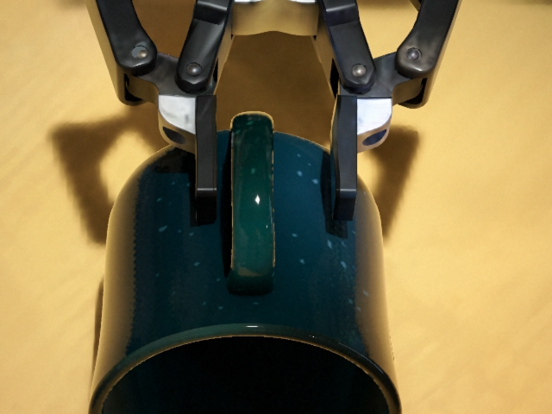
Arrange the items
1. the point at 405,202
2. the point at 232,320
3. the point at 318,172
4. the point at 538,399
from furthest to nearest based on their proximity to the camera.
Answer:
the point at 405,202 → the point at 538,399 → the point at 318,172 → the point at 232,320

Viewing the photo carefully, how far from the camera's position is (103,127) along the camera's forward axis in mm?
875

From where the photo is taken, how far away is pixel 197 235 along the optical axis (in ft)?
2.353

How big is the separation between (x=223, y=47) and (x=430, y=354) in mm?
151

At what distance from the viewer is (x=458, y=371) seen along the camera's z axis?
80.5 cm

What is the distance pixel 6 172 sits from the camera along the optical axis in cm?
85.9

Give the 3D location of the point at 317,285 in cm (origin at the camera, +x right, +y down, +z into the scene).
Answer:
(1.4, 2.6, 70.6)

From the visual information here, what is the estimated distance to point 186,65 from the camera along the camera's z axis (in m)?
0.718

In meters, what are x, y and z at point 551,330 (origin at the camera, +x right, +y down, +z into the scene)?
(0.104, 0.047, 0.817)

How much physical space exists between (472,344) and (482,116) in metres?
0.114

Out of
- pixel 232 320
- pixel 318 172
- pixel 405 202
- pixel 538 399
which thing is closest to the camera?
pixel 232 320

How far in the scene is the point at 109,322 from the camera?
0.725m

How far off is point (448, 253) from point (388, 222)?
2.7 centimetres

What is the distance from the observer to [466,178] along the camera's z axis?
86.3 cm

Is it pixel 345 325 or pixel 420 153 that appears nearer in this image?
pixel 345 325

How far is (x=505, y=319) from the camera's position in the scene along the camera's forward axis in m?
0.820

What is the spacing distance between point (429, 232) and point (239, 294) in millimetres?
168

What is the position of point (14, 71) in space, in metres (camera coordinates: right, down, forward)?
(-0.108, -0.056, 0.892)

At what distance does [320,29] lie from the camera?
73.7 cm

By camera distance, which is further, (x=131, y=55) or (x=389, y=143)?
(x=389, y=143)

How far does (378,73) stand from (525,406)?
0.148 m

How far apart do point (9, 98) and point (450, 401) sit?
0.225 m

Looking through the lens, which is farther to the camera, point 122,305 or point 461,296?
point 461,296
